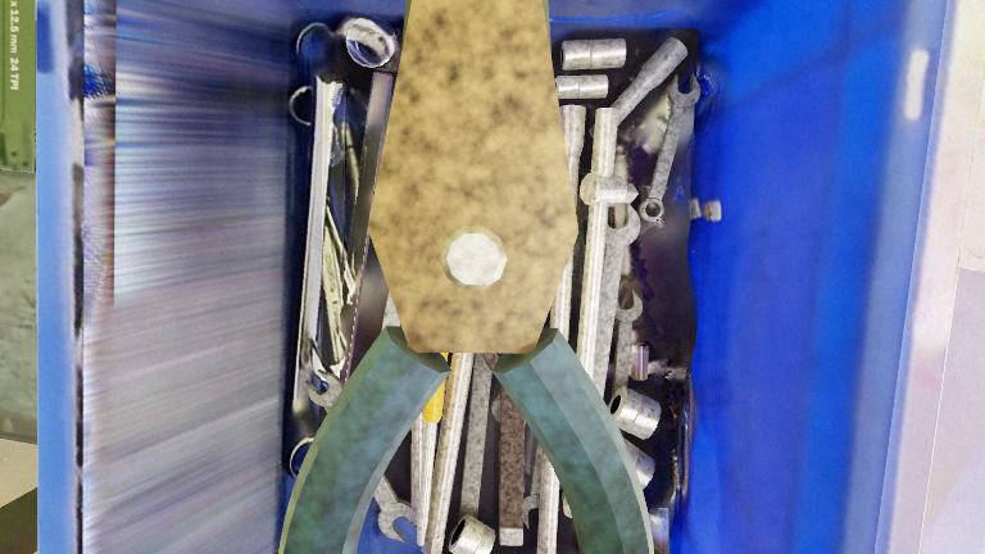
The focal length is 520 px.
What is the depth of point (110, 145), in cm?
17.9
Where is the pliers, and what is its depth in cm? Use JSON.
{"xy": [488, 134], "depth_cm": 7.3}
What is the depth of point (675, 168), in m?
0.328
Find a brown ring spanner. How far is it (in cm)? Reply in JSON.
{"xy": [509, 467], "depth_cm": 33.0}
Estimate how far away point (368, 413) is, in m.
0.074
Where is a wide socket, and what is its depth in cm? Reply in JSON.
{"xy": [640, 412], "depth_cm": 31.2}
